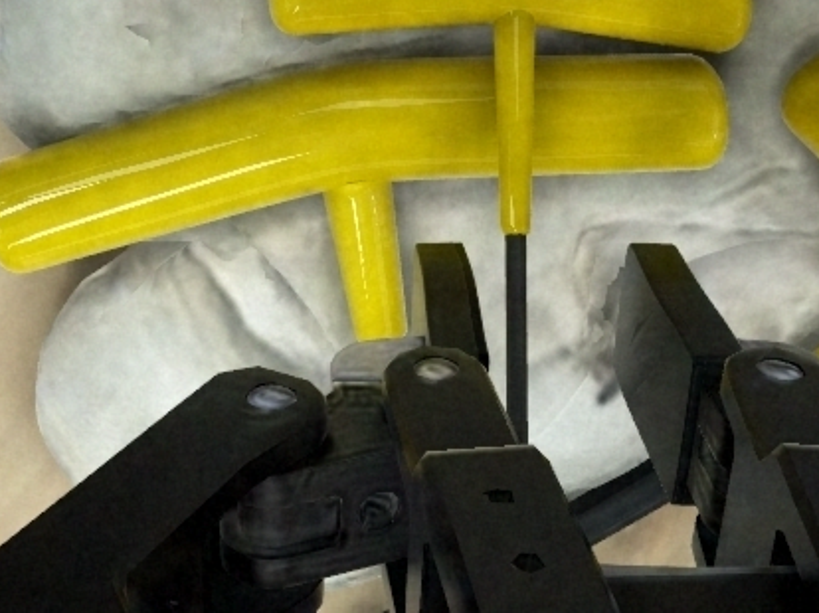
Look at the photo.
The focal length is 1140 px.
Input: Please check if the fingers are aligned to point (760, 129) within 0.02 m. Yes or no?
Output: no
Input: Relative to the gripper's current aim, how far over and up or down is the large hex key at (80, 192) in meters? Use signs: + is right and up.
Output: (-0.073, +0.008)
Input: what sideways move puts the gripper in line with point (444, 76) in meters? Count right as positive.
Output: -0.012
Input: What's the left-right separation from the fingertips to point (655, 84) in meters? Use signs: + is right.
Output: +0.023
